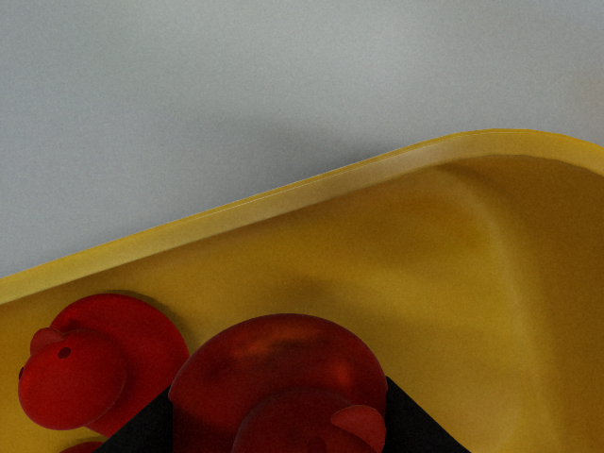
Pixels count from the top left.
From where the picture was taken, pixel [0, 366] is about 16.5 cm away.
The real-world distance between pixel [303, 247] and pixel [519, 152] is approximately 8.4 cm.
Depth comparison of pixel [519, 152] and pixel [245, 192]: the farther is pixel [245, 192].
Pixel [252, 239] sits 15.3 cm from the camera.
The camera sees pixel [259, 71] at a depth of 14.1 cm.
From the lens, pixel [16, 66] is about 14.0 cm away.
